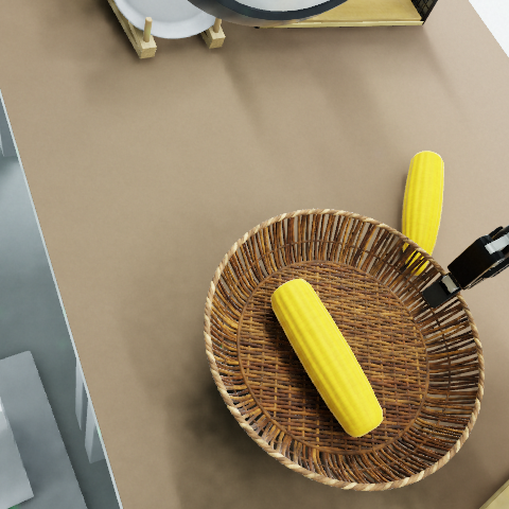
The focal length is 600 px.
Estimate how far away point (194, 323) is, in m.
0.614
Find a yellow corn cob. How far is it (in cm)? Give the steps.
Position in the image: (417, 198)
Edges: (403, 200), (441, 204)
Size in pixels = √((441 − 403)² + (204 − 200)²) = 38 px
True size ≈ 4.8 cm
Distance = focal length × true size ÷ size in pixels = 600 × 4.8 ÷ 38 = 75.8 cm
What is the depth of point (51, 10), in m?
0.754
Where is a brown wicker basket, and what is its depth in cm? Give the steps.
Position in the image: (268, 373)
Edges: (255, 227), (432, 473)
Size in pixels = √((432 − 255)² + (473 − 227)²) = 303 px
True size ≈ 27.7 cm
Distance = focal length × true size ÷ size in pixels = 600 × 27.7 ÷ 303 = 54.9 cm
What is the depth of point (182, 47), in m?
0.798
